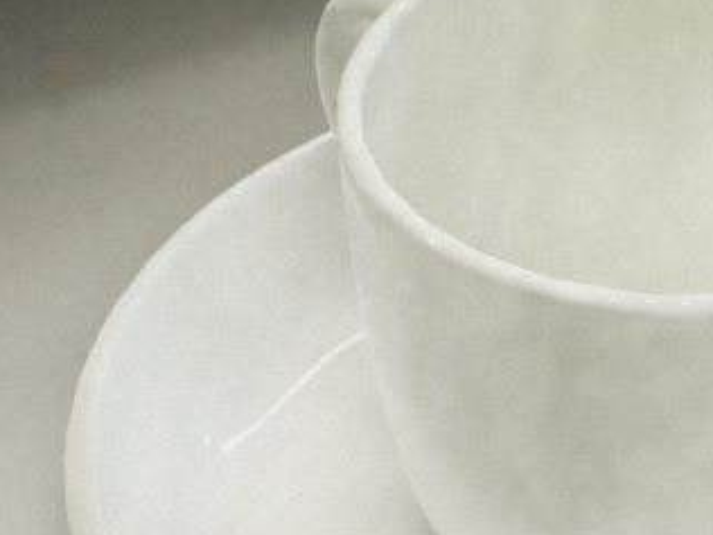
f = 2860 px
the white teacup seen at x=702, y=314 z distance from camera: 23.4 centimeters
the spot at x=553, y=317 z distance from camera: 23.8 centimeters
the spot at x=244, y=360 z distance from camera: 30.6 centimeters
